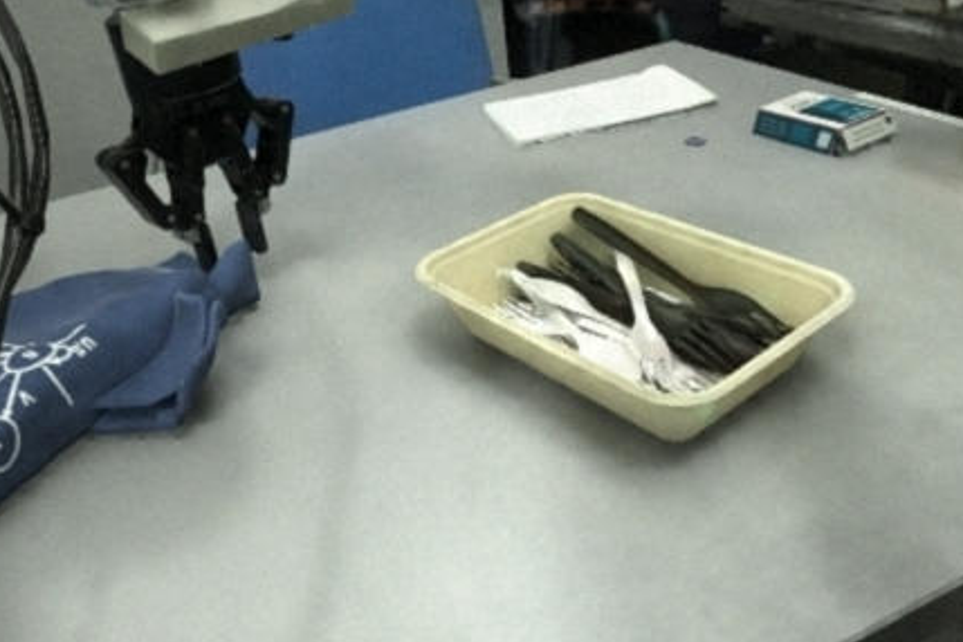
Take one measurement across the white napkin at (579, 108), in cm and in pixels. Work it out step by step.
Actual size ≈ 21.7 cm
Edge pixels: (498, 126), (695, 83)
Size in the image = √((695 − 498)² + (126 − 83)²) = 202 px
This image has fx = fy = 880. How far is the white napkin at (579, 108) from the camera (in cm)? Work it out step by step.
Distance from the camera = focal length × actual size / size in the image = 880 × 21.7 / 202 = 94.5 cm
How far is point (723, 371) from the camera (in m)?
0.470
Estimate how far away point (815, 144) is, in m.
0.743
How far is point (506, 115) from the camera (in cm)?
90.6
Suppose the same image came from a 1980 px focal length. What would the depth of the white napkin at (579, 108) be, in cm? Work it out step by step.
Distance from the camera = focal length × actual size / size in the image = 1980 × 21.7 / 202 = 212.7 cm
